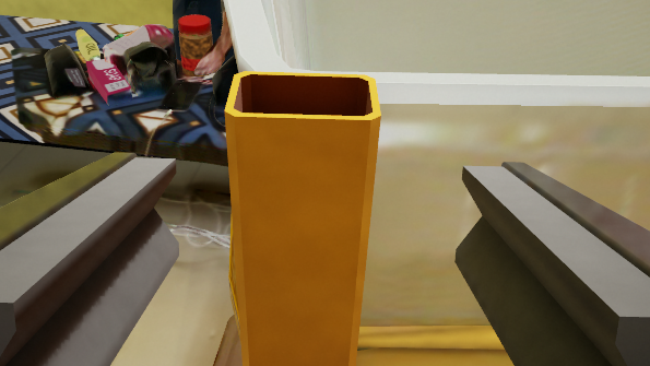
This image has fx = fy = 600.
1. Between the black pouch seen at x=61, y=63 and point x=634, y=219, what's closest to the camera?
Point x=634, y=219
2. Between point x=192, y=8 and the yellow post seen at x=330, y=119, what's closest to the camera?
The yellow post seen at x=330, y=119
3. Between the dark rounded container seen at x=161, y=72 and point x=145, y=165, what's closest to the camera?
Point x=145, y=165
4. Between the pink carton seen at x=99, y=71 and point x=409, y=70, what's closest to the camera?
Point x=409, y=70
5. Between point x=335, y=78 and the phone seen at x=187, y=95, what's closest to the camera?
Point x=335, y=78
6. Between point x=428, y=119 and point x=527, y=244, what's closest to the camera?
Point x=527, y=244
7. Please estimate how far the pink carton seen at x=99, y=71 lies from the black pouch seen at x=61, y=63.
12.4 cm
